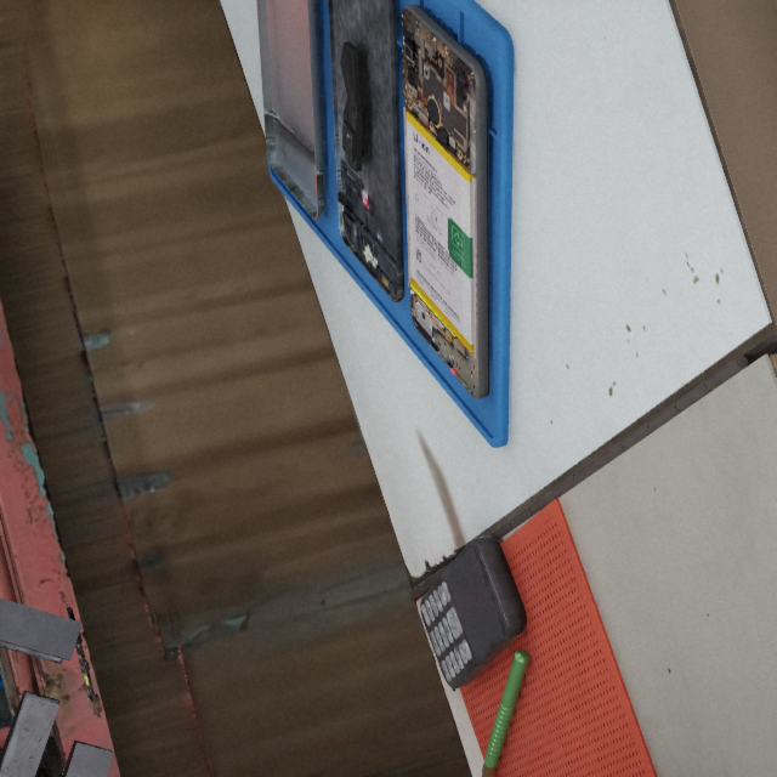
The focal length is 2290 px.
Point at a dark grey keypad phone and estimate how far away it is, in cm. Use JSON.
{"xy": [485, 624], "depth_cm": 104.3}
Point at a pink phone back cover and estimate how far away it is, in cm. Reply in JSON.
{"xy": [298, 30], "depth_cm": 111.6}
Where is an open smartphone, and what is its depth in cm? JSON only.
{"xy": [451, 307], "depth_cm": 99.9}
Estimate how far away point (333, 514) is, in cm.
213.4
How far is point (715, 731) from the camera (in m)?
0.876
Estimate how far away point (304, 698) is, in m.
2.076
